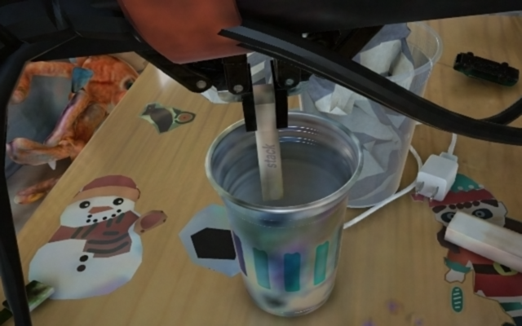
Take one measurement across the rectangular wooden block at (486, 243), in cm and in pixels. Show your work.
Actual span: about 2.8 cm
Edge pixels: (481, 255), (495, 224)
Span in the image = sqrt((495 - 481)^2 + (255 - 224)^2) = 34 px
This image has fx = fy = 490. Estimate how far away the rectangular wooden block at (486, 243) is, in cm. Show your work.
Distance from the camera = focal length * actual span / span in the image = 490 * 2.8 / 34 = 40.4 cm
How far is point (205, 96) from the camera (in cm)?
34.2
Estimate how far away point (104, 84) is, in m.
1.31
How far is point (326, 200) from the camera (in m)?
0.27
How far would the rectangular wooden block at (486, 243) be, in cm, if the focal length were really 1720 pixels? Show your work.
Distance from the camera = focal length * actual span / span in the image = 1720 * 2.8 / 34 = 141.6 cm
